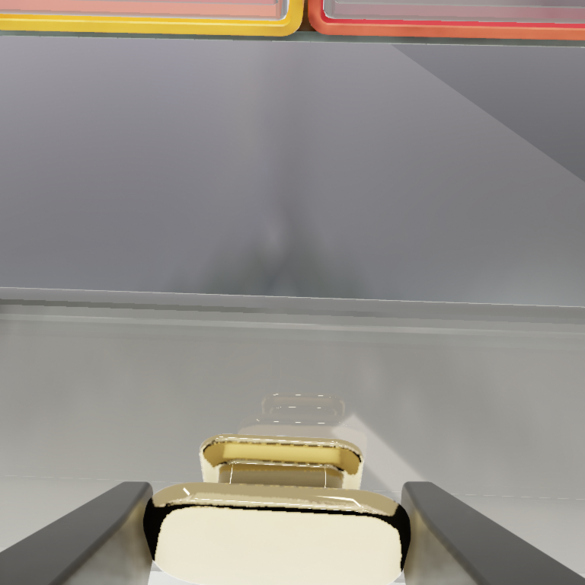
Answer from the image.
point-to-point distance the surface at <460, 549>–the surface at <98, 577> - 4 cm
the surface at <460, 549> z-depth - 7 cm
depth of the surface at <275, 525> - 9 cm
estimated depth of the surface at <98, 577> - 8 cm
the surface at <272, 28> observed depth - 12 cm
